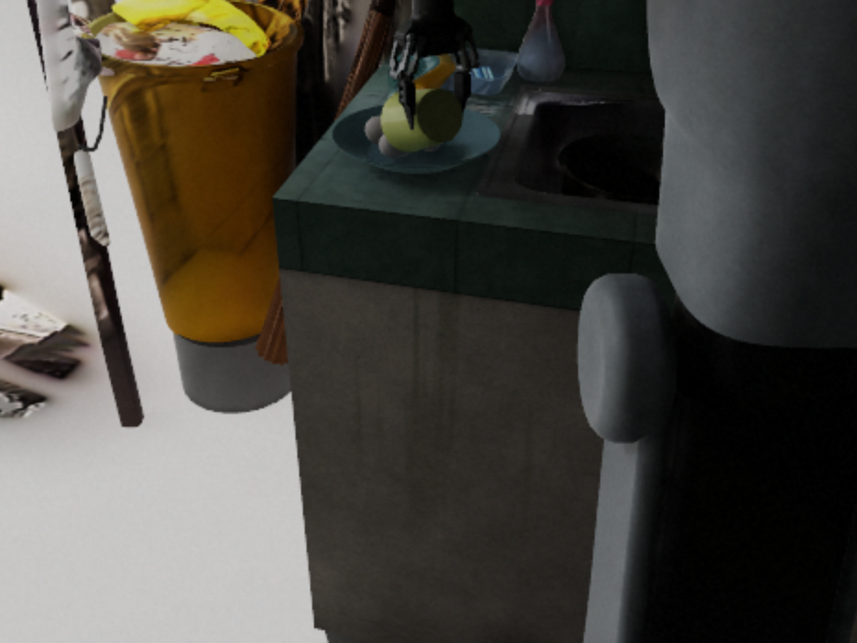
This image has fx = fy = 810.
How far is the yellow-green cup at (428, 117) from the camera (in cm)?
108.0
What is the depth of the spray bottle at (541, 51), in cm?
134.6
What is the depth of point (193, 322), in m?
1.847
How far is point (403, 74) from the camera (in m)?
0.950
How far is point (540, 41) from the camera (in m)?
1.373
